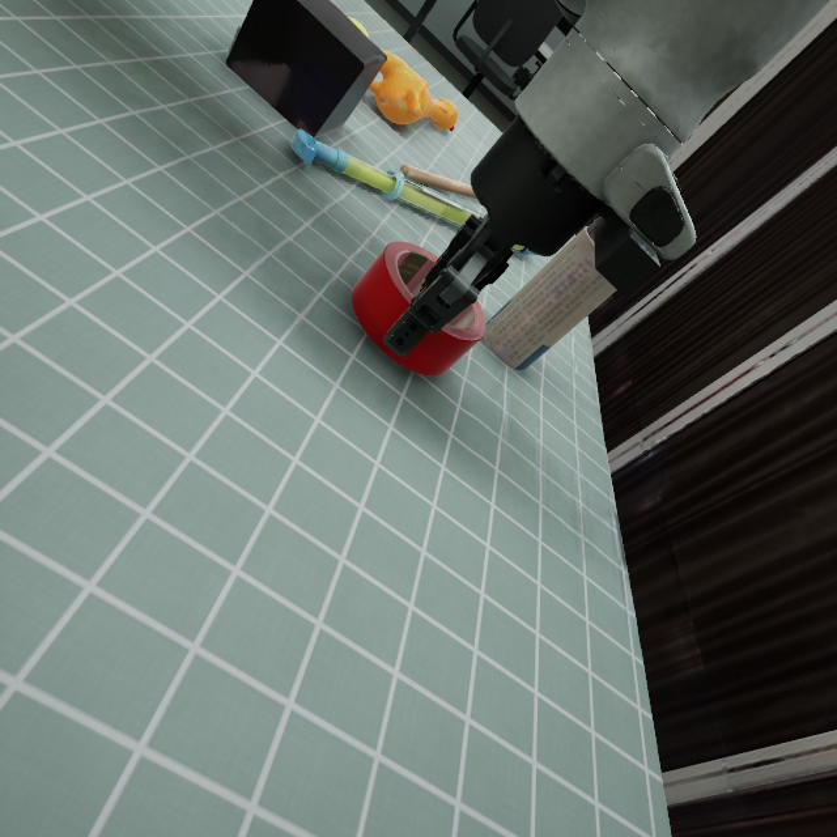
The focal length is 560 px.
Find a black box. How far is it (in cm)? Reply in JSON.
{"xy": [310, 81], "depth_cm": 56.2}
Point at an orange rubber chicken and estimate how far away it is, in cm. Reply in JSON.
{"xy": [400, 85], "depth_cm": 76.3}
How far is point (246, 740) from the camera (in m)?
0.224
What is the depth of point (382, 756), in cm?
25.5
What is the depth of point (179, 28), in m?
0.559
